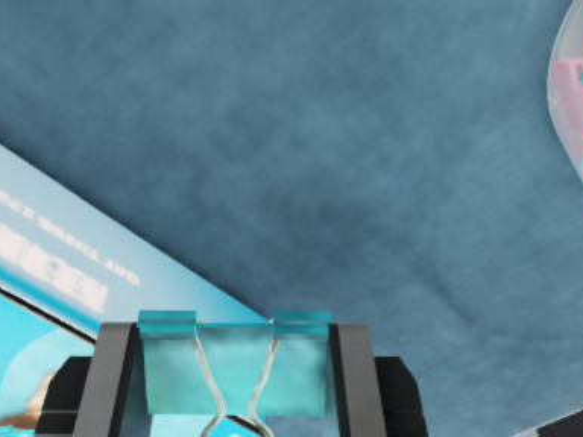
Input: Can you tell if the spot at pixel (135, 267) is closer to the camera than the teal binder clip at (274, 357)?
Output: No.
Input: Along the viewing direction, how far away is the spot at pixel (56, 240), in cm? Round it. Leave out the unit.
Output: 19
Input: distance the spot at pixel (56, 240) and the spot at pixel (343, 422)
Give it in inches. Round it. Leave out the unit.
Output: 5
